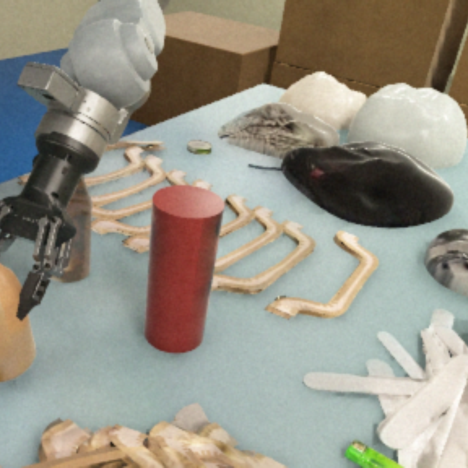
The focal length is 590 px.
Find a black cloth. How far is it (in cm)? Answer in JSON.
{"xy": [392, 179], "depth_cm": 108.4}
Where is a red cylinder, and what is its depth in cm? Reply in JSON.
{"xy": [195, 225], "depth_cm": 60.6}
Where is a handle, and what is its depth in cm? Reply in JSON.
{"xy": [270, 277], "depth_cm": 83.6}
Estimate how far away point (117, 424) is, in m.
0.578
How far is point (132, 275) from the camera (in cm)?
82.4
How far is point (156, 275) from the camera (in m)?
0.650
